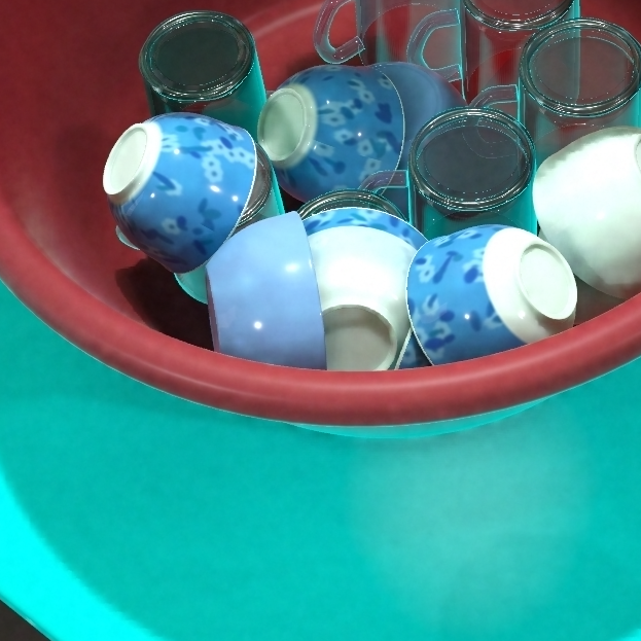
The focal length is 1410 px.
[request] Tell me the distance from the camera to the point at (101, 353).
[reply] 57.0 cm
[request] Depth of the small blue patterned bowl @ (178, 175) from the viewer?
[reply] 66.6 cm
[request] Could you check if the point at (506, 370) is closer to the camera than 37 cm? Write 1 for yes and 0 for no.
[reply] 0
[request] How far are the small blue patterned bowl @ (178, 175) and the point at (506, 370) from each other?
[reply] 20.7 cm
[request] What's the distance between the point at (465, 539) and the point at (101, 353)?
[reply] 20.7 cm
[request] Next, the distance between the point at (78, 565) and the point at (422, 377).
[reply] 23.2 cm
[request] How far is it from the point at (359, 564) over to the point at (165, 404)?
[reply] 13.4 cm
